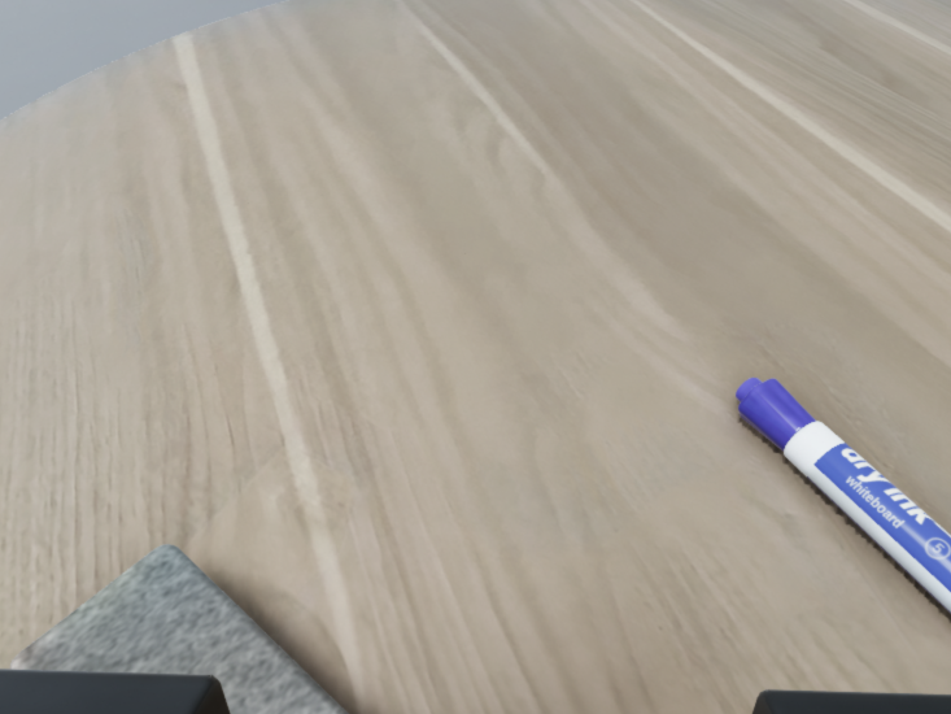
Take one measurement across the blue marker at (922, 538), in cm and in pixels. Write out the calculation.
True size ≈ 1.8 cm
Endpoints: (899, 565), (937, 523)
Apparent size = sqrt((937 - 899)^2 + (565 - 523)^2) = 57 px
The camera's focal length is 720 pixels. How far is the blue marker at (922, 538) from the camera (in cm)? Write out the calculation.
Depth = focal length * true size / apparent size = 720 * 1.8 / 57 = 22.7 cm
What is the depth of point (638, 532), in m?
0.248
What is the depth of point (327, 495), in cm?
25.9
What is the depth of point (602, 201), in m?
0.384
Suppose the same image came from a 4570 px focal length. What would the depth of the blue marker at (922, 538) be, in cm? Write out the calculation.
Depth = focal length * true size / apparent size = 4570 * 1.8 / 57 = 144.3 cm
